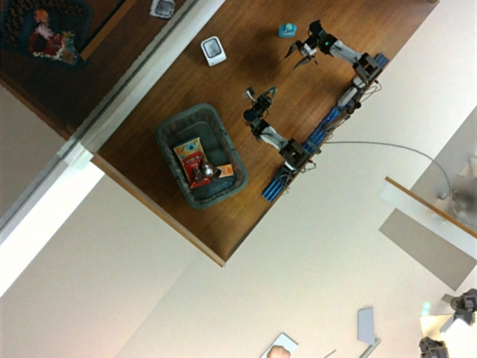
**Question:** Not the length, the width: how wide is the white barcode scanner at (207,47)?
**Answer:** 0.09 meters

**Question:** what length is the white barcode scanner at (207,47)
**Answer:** 0.12 meters

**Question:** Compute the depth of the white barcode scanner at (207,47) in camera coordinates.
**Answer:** 4.54 meters

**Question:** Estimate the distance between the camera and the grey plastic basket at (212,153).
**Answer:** 4.53 meters

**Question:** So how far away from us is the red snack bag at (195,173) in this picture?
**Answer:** 4.46 meters

